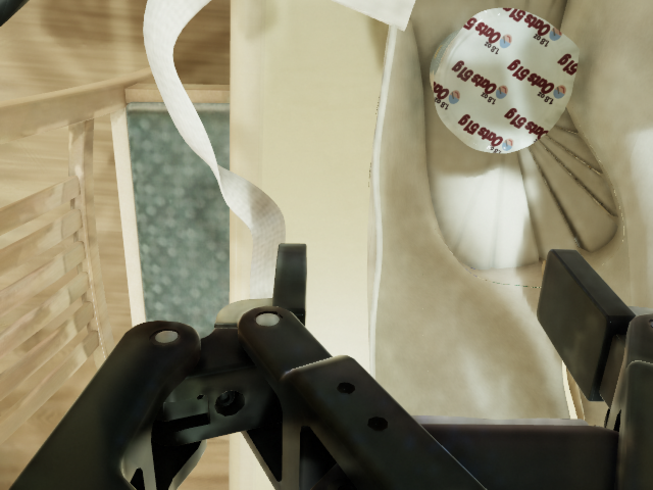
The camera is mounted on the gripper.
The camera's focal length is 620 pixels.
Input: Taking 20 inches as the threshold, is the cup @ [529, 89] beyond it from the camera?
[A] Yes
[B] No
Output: B
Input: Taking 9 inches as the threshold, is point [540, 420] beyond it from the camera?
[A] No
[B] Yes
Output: A
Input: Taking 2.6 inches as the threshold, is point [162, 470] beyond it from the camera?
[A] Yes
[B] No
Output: A
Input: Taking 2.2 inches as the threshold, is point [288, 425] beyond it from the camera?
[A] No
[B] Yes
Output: B
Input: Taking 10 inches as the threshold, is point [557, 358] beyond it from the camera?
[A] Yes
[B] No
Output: A
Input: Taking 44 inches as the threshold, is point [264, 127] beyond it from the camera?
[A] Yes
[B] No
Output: B
